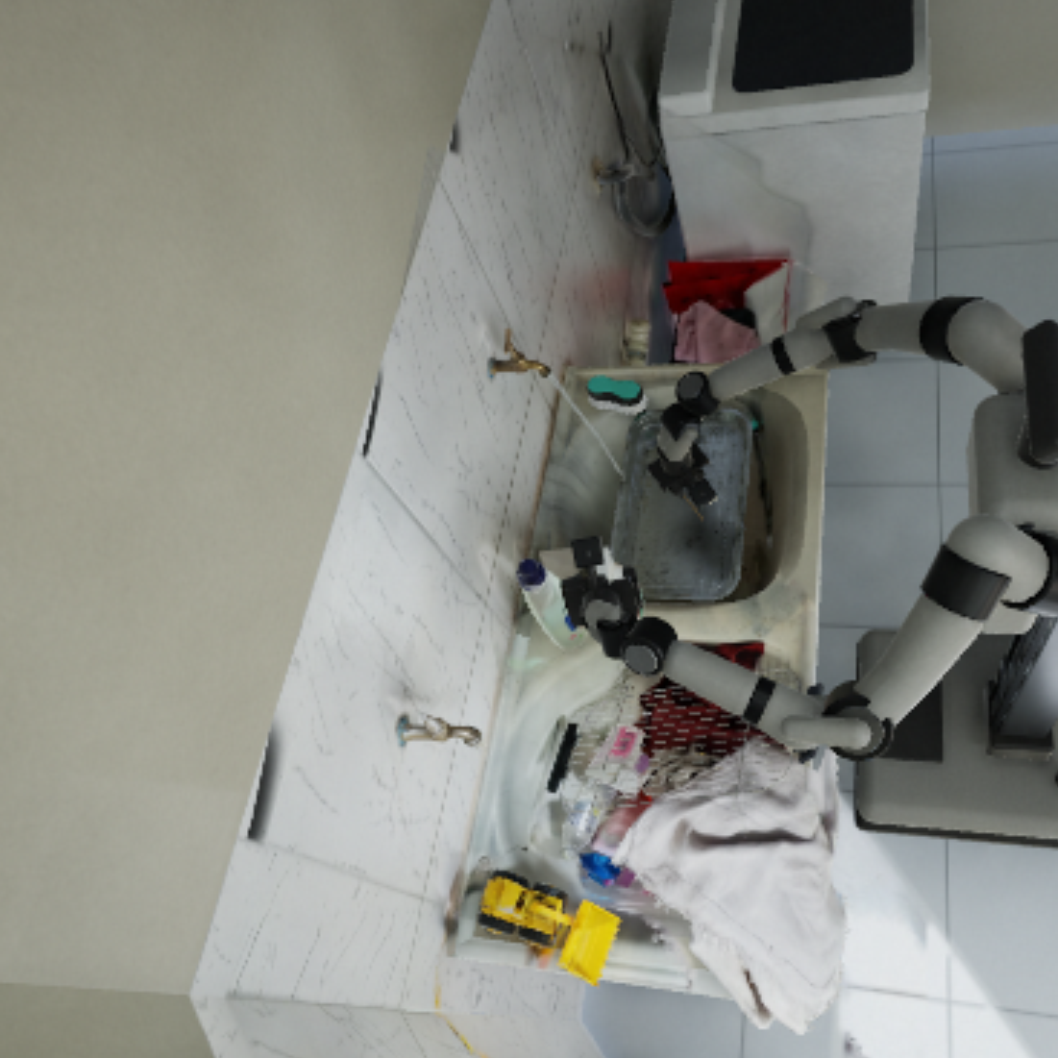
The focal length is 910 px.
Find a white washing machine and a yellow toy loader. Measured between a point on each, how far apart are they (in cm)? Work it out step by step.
White washing machine: pixel (828, 136), depth: about 219.4 cm
Yellow toy loader: pixel (505, 903), depth: about 136.5 cm
Offset in the image plane: about 167.6 cm
Depth offset = 219.4 - 136.5 = 82.9 cm
Distance = sqrt(offset in the image plane^2 + depth offset^2) = sqrt(167.6^2 + 82.9^2) = 187.0 cm
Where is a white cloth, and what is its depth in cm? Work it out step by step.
Pixel: (771, 912)
Edges: (698, 781), (844, 945)
Apparent span = sqrt((844 - 698)^2 + (945 - 781)^2) = 220 px
True span: about 31.7 cm
Distance = focal length * true span / apparent span = 910 * 31.7 / 220 = 131.1 cm
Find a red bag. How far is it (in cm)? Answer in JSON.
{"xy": [699, 283], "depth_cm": 254.8}
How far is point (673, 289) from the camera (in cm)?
256.4
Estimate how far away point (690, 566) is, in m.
1.745
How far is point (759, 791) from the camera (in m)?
1.374
